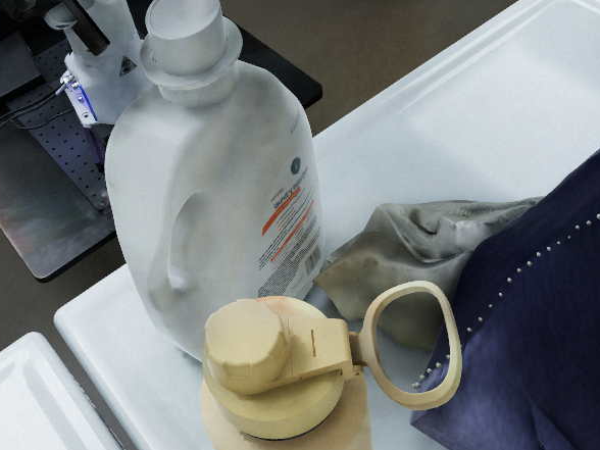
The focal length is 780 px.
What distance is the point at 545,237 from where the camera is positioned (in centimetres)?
57.0

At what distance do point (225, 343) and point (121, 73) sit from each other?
0.967 m

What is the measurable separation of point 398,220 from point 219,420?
31.8cm

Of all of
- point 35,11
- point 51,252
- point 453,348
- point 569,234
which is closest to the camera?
point 453,348

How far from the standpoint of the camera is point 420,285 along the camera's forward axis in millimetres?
402

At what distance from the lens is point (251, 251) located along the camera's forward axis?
22.48 inches

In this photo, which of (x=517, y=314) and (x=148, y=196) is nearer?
(x=148, y=196)

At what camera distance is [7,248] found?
224.0 cm

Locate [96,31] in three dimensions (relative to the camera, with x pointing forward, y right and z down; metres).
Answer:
(0.479, -0.128, -0.122)

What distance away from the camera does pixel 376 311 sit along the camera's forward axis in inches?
15.85

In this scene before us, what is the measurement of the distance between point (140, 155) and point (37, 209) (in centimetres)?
87.6

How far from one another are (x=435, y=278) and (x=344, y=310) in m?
0.083

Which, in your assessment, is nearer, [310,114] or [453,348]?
[453,348]

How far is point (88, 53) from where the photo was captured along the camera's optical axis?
120.9 cm

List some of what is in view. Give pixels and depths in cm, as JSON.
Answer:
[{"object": "translucent laundry detergent jug", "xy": [202, 198], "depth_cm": 53.4}, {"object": "black rectangular box", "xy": [8, 85], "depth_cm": 145.4}]

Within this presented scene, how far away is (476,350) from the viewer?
1.753 feet

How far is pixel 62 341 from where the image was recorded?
2.024 metres

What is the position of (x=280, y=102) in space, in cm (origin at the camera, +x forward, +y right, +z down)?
(53.4, -1.4, -8.4)
